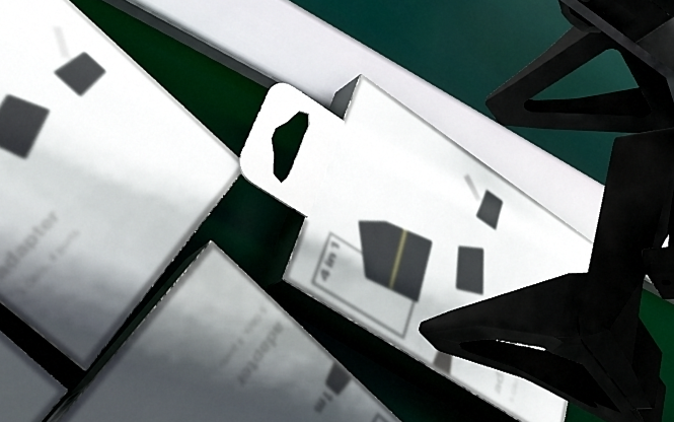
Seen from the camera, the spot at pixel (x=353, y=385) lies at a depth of 34.1cm.
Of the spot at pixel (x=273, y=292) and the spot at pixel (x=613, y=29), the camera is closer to the spot at pixel (x=613, y=29).
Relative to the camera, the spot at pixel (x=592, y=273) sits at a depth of 27.7cm.
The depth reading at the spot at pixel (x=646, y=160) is 29.1cm.
